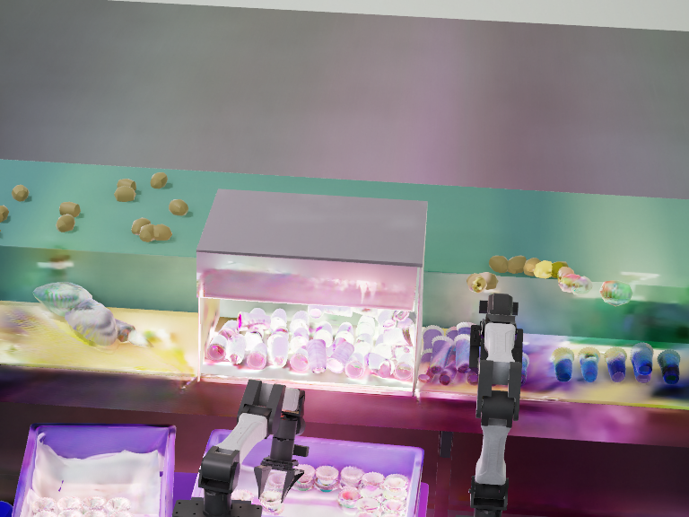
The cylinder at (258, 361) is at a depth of 470 cm.
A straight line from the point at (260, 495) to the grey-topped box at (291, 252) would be 61 cm long.
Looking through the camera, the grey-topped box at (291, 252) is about 442 cm away.
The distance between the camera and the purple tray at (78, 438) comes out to 467 cm.
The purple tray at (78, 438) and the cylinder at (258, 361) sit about 52 cm from each other.
